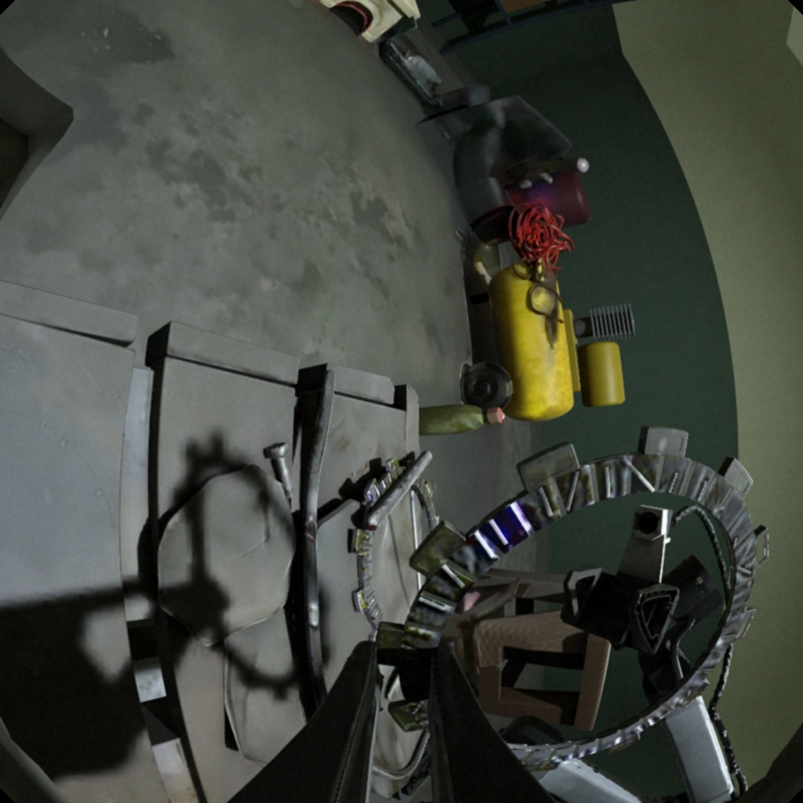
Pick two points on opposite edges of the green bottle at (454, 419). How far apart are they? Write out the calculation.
Actual size ≈ 5.8 cm
Edges: (453, 403), (455, 434)
Size in the image = √((455 - 453)² + (434 - 403)²) = 31 px
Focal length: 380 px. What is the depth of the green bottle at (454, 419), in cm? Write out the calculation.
Depth = focal length × actual size / size in the image = 380 × 5.8 / 31 = 71.1 cm
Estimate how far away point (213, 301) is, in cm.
48.0
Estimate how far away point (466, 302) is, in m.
1.25
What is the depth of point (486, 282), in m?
1.46
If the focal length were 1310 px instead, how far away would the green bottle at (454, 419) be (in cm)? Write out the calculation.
Depth = focal length × actual size / size in the image = 1310 × 5.8 / 31 = 245.1 cm
